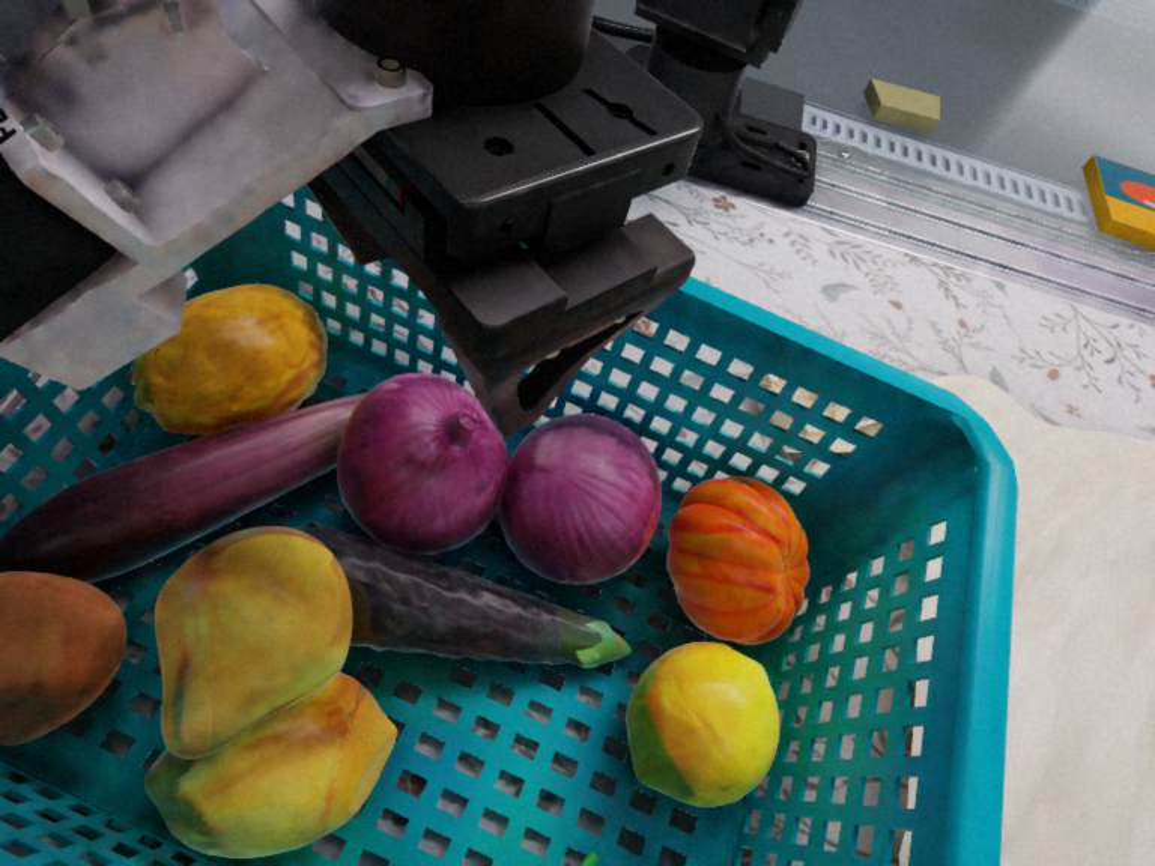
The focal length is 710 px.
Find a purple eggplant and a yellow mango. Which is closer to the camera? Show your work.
Purple eggplant: pixel (169, 489), depth: about 25.4 cm
Yellow mango: pixel (278, 587), depth: about 20.1 cm
Depths: 20.1 < 25.4
Closer to the camera: yellow mango
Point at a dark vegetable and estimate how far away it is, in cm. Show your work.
Position in the image: (513, 620)
Endpoints: (439, 655), (467, 572)
Size in the image = sqrt((467 - 439)^2 + (655 - 572)^2) = 88 px
Physical size: about 3.2 cm
Depth = focal length * physical size / size in the image = 710 * 3.2 / 88 = 25.8 cm
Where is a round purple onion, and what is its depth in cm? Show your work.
Position in the image: (432, 495)
Endpoints: (400, 550), (443, 377)
Size in the image = sqrt((443 - 400)^2 + (550 - 377)^2) = 178 px
Physical size: about 6.9 cm
Depth = focal length * physical size / size in the image = 710 * 6.9 / 178 = 27.5 cm
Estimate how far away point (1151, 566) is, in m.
0.332
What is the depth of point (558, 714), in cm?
27.9
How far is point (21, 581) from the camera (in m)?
0.220
